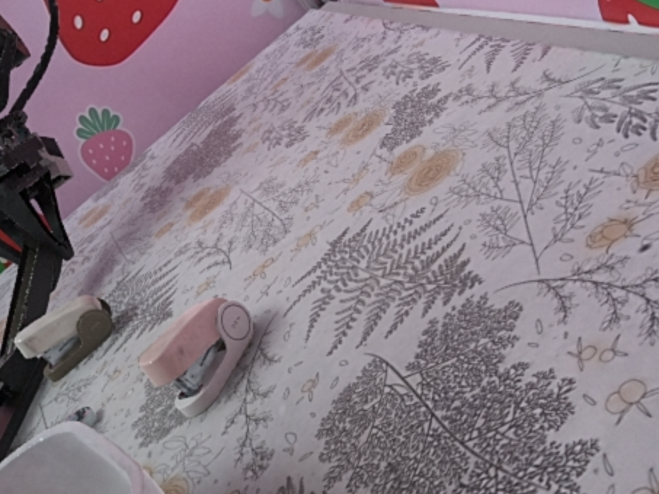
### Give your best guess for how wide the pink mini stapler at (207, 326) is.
2.3 inches.

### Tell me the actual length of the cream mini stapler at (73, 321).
2.3 inches.

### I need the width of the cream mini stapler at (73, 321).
1.6 inches.

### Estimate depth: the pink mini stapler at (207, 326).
19.6 inches.

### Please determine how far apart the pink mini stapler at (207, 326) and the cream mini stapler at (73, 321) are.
8.2 inches.

